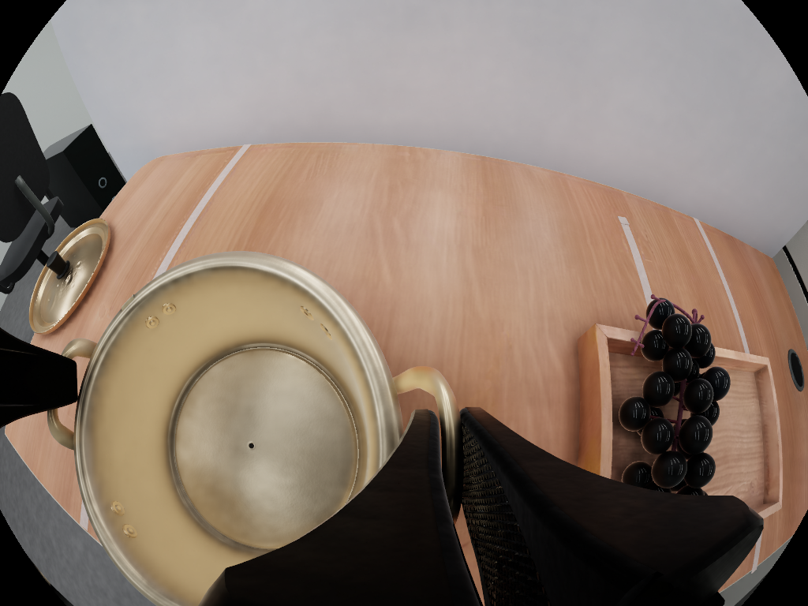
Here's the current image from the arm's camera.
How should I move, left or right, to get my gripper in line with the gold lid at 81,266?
Left

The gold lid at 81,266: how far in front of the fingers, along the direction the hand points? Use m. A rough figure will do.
Roughly 0.15 m

